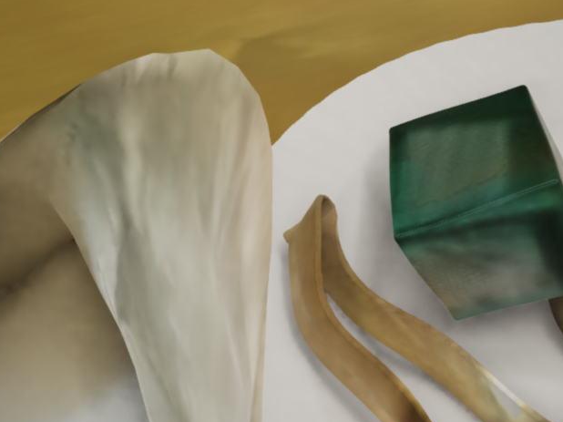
Would you say the dark green block at (499,196) lies more than 100 millimetres from where the camera is? True or false? true
The point at (39,147) is how far from the camera (mm)? 141
Estimate the distance between the camera and the brown curved strip at (332,343). (in mm) 177
does the point at (430,261) exceed 130 millimetres in distance from the camera
True or false? true
Checking: how far is the point at (39,147) from the point at (61,401) (mm)? 47
Please determine whether the point at (366,200) is closer to the camera than the point at (27,170). True or false? false
How much distance separates the camera from the point at (104,306) (mm)? 163
